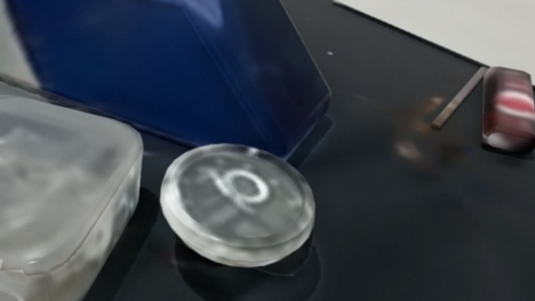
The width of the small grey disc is five centimetres.
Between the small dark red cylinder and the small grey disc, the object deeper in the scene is the small dark red cylinder.
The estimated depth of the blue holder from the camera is twenty-two centimetres.
